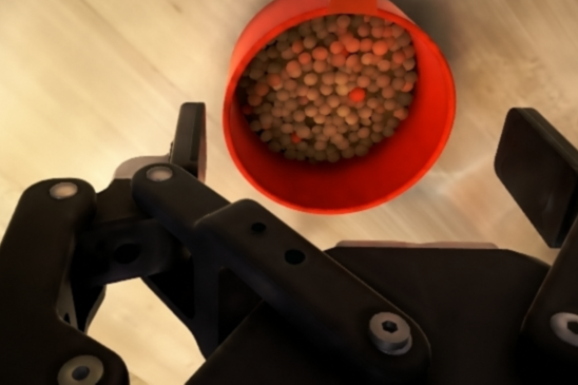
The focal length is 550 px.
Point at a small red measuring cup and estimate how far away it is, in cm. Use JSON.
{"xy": [305, 141], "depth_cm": 21.0}
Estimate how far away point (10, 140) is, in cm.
21.4
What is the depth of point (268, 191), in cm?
18.6
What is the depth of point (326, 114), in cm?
20.3
